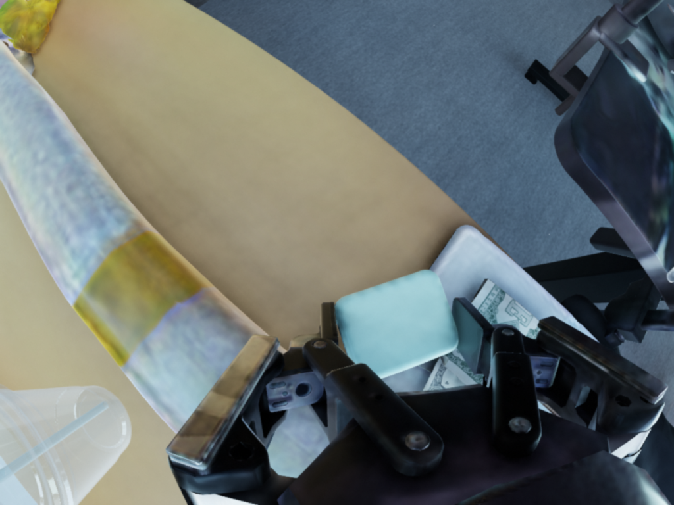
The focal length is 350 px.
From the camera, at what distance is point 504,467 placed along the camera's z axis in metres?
0.062

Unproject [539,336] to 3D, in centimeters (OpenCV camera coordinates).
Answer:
(7.6, 3.2, 11.3)

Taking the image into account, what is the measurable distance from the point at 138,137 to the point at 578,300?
37.2cm

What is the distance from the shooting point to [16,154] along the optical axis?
0.158 meters

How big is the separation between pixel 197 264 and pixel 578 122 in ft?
0.876

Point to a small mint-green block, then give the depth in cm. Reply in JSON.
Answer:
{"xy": [411, 313], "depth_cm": 15.5}

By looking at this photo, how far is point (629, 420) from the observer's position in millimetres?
65

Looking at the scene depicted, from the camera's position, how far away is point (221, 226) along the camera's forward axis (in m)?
0.231

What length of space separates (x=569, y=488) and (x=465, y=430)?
4.6 cm

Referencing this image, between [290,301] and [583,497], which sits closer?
[583,497]

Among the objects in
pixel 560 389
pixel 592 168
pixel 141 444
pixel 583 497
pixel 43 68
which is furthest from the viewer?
pixel 43 68

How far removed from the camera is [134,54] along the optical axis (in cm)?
25.0

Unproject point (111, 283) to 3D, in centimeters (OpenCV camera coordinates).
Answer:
(-11.2, 1.5, 14.7)

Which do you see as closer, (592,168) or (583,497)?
(583,497)

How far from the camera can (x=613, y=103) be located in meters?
0.174

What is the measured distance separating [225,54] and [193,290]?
21.1cm

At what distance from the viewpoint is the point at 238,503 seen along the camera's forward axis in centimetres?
6.3

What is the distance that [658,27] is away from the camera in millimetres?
179
